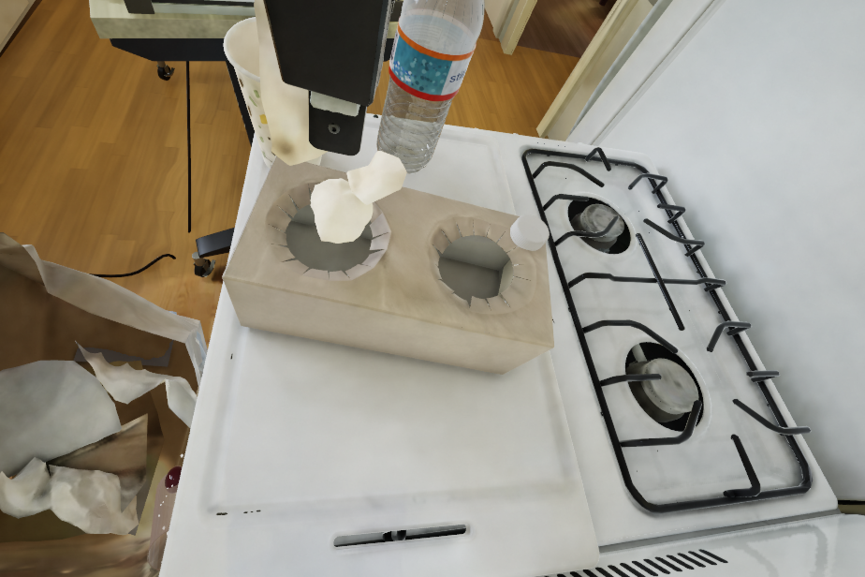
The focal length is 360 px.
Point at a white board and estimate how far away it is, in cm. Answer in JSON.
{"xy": [417, 450], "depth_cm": 26.8}
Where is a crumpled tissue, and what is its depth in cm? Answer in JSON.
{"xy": [85, 510], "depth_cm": 35.8}
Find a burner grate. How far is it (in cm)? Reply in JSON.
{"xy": [667, 509], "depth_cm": 32.8}
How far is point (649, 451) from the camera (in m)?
0.38
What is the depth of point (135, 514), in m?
0.41
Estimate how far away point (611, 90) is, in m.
0.73
